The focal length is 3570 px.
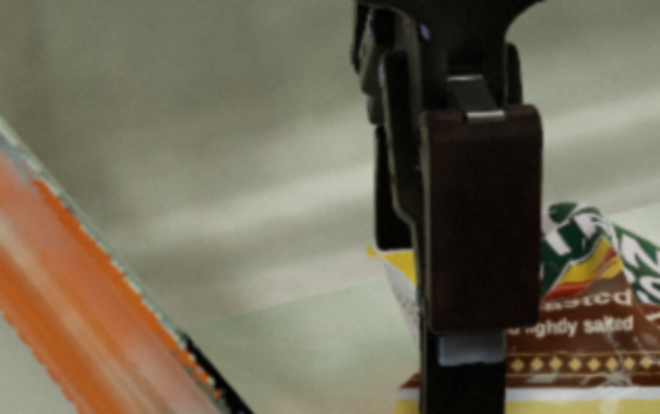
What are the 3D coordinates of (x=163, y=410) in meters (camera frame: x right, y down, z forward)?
(-0.038, 0.047, 0.820)

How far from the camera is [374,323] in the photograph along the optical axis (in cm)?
106.2

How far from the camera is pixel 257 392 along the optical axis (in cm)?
103.0

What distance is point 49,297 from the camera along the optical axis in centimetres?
86.0

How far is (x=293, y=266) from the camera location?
1083 millimetres

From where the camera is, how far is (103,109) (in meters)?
1.062

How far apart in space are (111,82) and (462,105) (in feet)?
0.671

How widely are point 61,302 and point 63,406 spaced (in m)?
0.042

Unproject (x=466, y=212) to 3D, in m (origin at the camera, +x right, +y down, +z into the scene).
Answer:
(0.033, 0.001, 0.876)

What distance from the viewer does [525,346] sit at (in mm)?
948

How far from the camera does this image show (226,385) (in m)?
0.831

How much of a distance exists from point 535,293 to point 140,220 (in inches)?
8.59

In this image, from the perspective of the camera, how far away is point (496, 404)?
93.4 centimetres

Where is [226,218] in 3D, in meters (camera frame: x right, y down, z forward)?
(-0.031, 0.003, 1.085)

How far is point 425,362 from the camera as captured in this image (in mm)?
926
